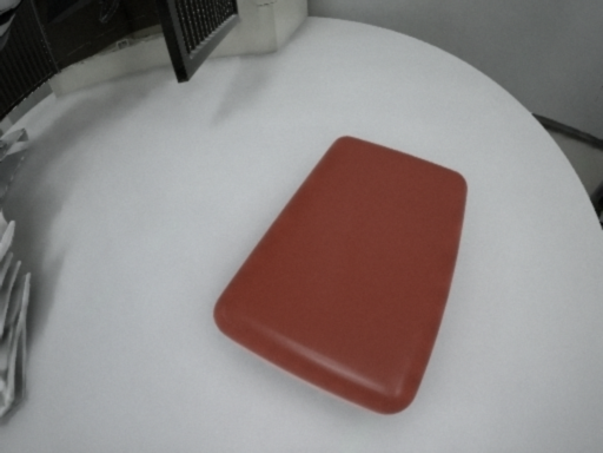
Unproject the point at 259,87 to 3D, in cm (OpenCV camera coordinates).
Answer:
(-3.8, -12.7, 23.2)

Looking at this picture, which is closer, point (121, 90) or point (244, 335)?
point (244, 335)

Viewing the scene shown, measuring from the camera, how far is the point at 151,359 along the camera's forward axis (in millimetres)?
96

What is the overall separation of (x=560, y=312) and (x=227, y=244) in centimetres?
17.4

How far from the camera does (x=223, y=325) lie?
7.3cm

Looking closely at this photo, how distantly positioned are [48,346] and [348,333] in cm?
15.4

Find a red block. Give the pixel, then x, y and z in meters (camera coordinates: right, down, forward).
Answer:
[342,264], at (0.012, 0.011, 0.080)

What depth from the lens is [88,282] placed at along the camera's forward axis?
0.119 meters

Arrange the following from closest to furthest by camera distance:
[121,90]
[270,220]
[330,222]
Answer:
1. [330,222]
2. [270,220]
3. [121,90]

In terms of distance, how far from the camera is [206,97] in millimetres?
230

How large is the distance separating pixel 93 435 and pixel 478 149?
11.00 inches

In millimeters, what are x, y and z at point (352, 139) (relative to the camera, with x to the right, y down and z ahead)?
(22, -38, 116)

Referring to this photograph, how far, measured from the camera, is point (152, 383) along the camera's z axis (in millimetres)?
90

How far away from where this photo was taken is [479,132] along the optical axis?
0.180 m

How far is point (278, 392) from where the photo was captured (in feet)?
0.292

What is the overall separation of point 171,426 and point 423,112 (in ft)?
0.829

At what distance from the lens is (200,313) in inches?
4.29

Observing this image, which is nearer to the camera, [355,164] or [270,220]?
[355,164]
